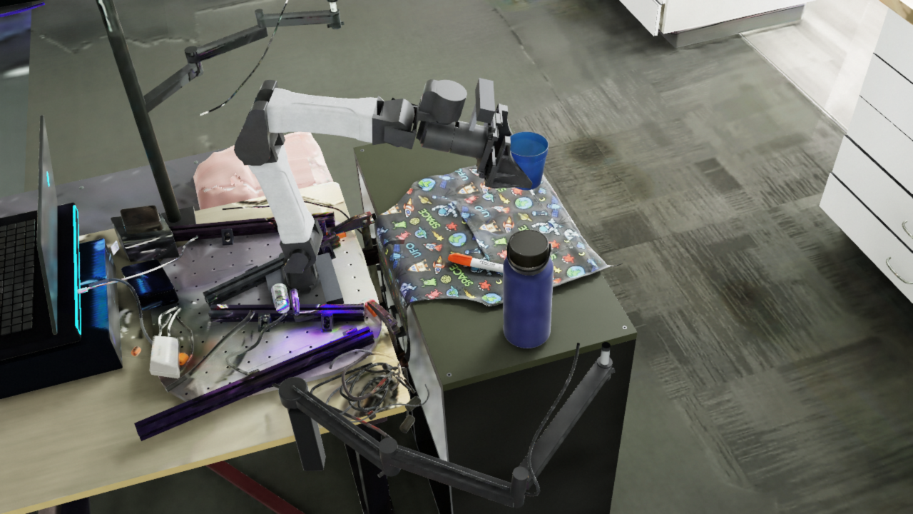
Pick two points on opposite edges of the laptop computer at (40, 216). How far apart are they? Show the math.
Real size ~ 46.5 cm
Endpoints: (40, 115), (40, 350)
Apparent size = 350 - 115 = 235 px
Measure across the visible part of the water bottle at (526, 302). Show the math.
Real size ~ 8.9 cm
Endpoints: (503, 302), (551, 302)
Apparent size = 551 - 503 = 48 px
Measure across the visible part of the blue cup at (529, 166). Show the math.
Real size ~ 10.3 cm
Endpoints: (528, 131), (531, 189)
Apparent size = sqrt((531 - 528)**2 + (189 - 131)**2) = 58 px
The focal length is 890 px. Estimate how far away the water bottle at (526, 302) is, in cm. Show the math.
Distance = focal length * real size / apparent size = 890 * 8.9 / 48 = 165.0 cm
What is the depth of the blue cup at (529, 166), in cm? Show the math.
Distance = focal length * real size / apparent size = 890 * 10.3 / 58 = 158.1 cm
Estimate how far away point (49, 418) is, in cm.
163.6
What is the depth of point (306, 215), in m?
1.697
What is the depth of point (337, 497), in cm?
233.2
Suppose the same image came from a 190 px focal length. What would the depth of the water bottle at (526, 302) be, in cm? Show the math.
Distance = focal length * real size / apparent size = 190 * 8.9 / 48 = 35.2 cm
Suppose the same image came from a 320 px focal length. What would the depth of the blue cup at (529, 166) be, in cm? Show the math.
Distance = focal length * real size / apparent size = 320 * 10.3 / 58 = 56.8 cm
